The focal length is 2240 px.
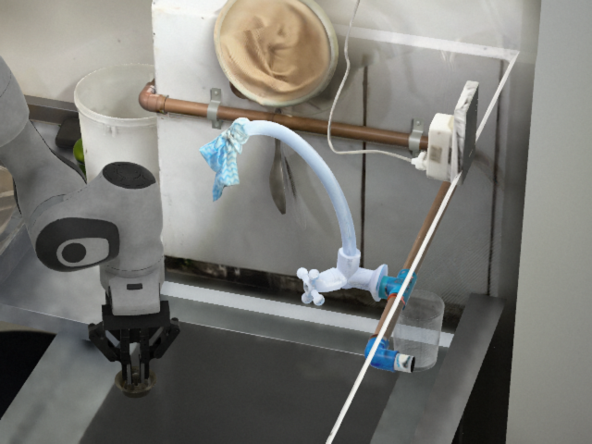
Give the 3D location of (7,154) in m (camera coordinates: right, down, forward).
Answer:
(-0.383, -0.089, 2.968)

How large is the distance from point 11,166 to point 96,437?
445 mm

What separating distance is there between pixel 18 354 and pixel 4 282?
550 mm

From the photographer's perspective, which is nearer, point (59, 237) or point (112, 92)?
point (59, 237)

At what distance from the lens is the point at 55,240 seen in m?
2.92

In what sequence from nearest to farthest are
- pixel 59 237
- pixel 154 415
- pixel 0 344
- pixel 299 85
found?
pixel 59 237
pixel 299 85
pixel 154 415
pixel 0 344

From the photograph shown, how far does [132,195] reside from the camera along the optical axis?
2.93 m

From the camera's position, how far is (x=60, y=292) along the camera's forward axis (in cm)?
336.7

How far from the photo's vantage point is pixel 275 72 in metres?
3.15

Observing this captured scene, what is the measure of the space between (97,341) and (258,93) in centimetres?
41.4

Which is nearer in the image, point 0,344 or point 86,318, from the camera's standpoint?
point 86,318

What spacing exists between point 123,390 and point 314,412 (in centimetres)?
36.8

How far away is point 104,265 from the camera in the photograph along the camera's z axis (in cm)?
300.8

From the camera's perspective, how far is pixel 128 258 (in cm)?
298.6

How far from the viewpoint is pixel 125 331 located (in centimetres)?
308.0

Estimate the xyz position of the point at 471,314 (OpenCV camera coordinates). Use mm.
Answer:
(256, 134, 3264)

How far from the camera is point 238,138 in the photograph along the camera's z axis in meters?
2.81
